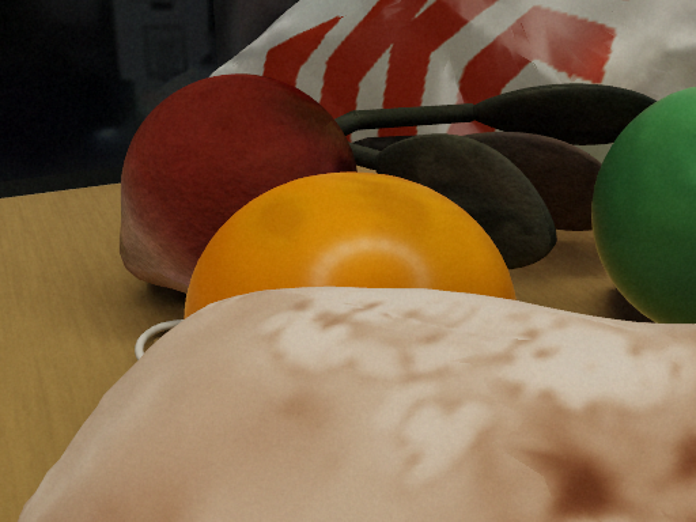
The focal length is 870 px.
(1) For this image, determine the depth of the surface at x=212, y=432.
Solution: 10.8 cm
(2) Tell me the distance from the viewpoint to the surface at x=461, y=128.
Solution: 44.2 cm
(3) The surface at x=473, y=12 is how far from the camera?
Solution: 44.8 cm
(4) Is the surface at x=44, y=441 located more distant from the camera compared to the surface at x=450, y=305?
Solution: Yes
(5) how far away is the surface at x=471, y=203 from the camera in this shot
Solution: 27.2 cm
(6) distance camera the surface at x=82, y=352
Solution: 26.8 cm
